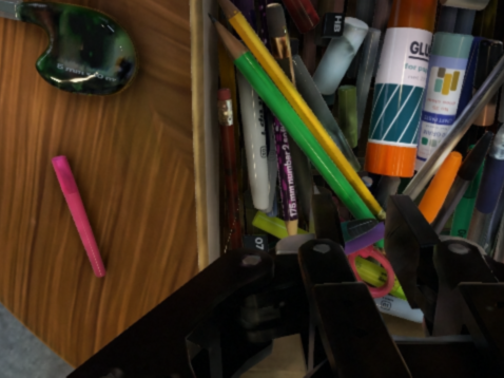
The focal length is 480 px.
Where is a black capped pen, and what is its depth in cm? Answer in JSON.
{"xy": [476, 153], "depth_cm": 24.2}
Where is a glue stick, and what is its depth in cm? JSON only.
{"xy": [406, 20], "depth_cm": 24.9}
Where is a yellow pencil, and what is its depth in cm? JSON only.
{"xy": [335, 153], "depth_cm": 25.2}
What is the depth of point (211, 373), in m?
0.10
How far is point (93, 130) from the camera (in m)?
0.31
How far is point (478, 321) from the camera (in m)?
0.09
